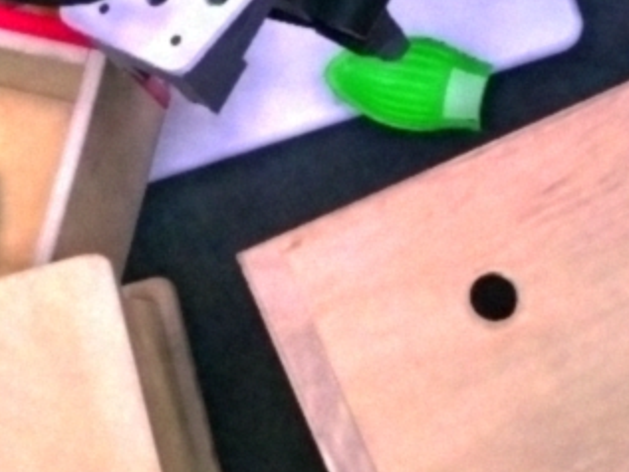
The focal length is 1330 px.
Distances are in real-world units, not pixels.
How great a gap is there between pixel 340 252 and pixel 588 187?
0.066m

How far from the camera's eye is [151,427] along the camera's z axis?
37.1 centimetres

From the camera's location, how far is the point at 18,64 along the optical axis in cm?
42.3

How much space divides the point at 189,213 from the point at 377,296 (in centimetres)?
15.3

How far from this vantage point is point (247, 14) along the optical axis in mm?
333

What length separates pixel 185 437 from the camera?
0.465 meters

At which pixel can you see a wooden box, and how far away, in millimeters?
(403,441), 345 millimeters

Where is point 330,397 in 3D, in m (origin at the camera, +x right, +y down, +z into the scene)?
(0.004, 0.042, 0.348)

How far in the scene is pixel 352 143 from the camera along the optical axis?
1.589 feet

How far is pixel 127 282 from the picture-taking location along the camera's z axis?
48.7 centimetres

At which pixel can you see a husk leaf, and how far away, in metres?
(433,102), 0.473 metres

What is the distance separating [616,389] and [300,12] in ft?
0.414

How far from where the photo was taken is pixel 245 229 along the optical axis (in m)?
0.485

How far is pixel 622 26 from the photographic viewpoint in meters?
0.480

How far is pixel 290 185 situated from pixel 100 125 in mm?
99

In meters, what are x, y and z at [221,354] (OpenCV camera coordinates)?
(-0.034, 0.043, 0.482)
